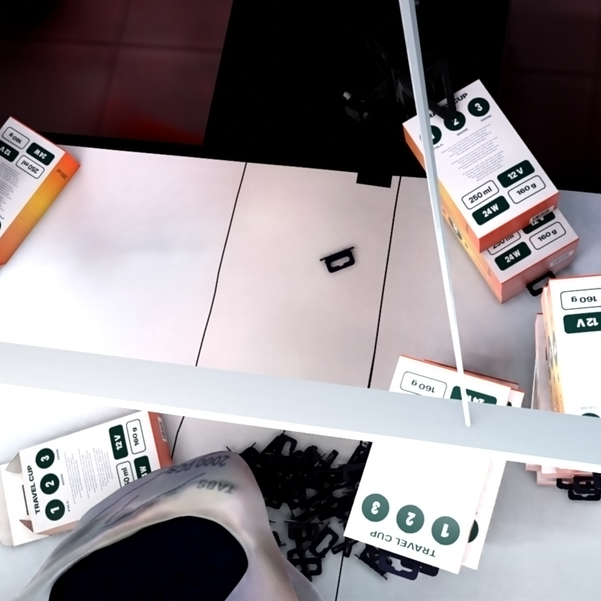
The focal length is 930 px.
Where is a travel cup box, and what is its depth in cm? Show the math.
Location: (417, 509)
Edge pixels: (357, 492), (472, 525)
Apparent size = √((472 − 357)² + (525 − 492)²) = 120 px
Physical size ≈ 11.7 cm
Distance from the camera = focal length × physical size ÷ apparent size = 930 × 11.7 ÷ 120 = 90.7 cm
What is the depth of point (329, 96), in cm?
197.7
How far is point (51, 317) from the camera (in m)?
1.394
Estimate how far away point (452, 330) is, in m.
0.339
